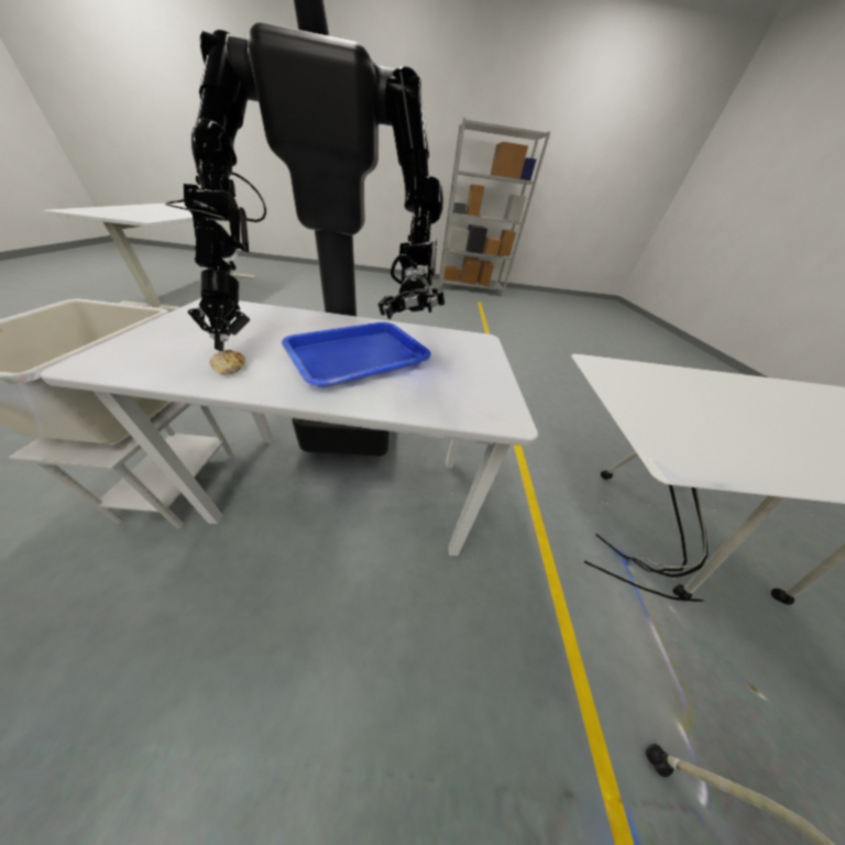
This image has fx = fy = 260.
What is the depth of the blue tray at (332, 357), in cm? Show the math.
Real size ≈ 38.1 cm
Edges: (293, 363), (421, 344)
Apparent size = sqrt((421 - 293)^2 + (363 - 344)^2) = 129 px
Distance = focal length * real size / apparent size = 260 * 38.1 / 129 = 76.8 cm
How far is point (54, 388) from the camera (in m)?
0.66
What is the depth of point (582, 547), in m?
1.22
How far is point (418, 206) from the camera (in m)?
0.76
